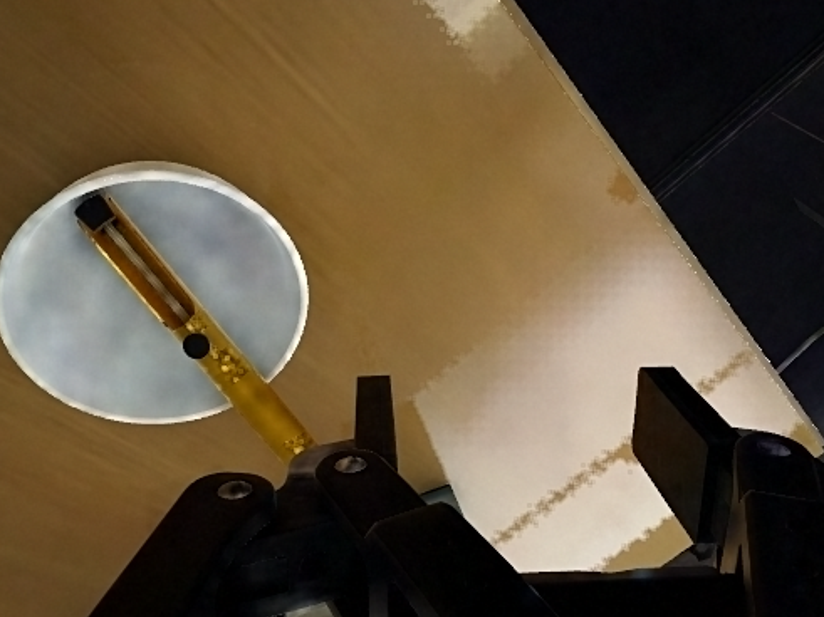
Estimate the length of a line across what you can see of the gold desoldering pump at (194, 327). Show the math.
Actual size ≈ 1.8 cm
Edges: (178, 341), (210, 315)
Apparent size = √((210 − 178)² + (341 − 315)²) = 41 px
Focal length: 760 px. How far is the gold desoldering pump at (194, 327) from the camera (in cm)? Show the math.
Depth = focal length × actual size ÷ apparent size = 760 × 1.8 ÷ 41 = 33.4 cm
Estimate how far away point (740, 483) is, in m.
0.116
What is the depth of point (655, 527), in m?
0.661
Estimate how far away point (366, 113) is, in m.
0.368
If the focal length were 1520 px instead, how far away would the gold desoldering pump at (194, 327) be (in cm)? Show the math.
Depth = focal length × actual size ÷ apparent size = 1520 × 1.8 ÷ 41 = 66.7 cm
